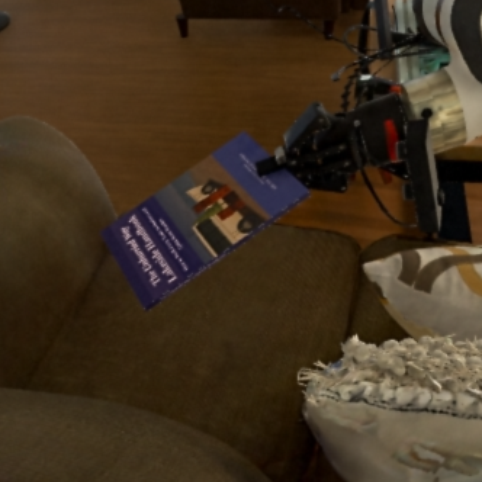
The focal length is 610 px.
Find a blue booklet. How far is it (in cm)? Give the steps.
Position in the image: (244, 201)
Endpoints: (123, 271), (258, 176)
Span in the image = √((258 − 123)² + (271 − 176)²) = 165 px
True span ≈ 19.8 cm
Distance = focal length × true span ÷ span in the image = 610 × 19.8 ÷ 165 = 73.2 cm
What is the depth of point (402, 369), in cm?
61.0
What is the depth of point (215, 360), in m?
1.090
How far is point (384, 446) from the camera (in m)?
0.620
